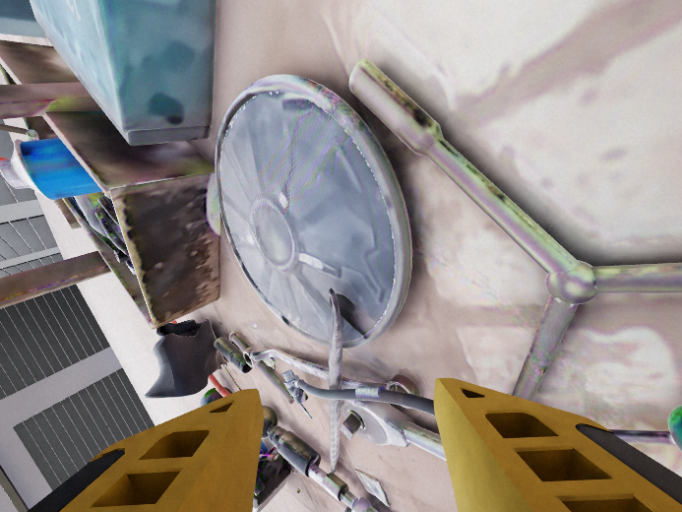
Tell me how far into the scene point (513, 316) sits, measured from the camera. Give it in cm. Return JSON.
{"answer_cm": 15.0}

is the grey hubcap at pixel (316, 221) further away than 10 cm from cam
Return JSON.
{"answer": true}

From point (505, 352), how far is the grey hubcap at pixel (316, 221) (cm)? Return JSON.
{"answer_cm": 13.3}

